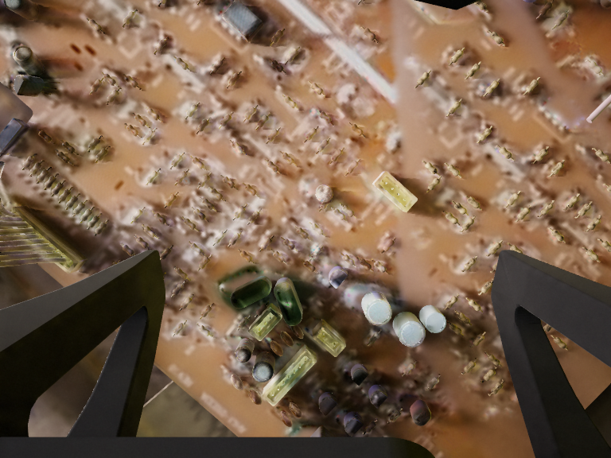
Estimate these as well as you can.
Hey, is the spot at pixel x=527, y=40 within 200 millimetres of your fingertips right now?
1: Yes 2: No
1
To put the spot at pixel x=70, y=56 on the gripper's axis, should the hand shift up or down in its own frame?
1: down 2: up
2
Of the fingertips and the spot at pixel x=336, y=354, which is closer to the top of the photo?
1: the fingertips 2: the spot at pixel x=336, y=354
1
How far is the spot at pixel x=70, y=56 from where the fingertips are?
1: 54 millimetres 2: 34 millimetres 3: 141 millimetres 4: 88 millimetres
4
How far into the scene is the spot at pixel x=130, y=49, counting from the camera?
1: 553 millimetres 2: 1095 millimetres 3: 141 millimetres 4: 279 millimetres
3
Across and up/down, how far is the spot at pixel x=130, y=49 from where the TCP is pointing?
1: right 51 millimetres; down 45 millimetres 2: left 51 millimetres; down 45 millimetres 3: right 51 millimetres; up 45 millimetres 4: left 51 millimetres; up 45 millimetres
4
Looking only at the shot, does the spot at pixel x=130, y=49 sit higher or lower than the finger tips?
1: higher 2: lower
1
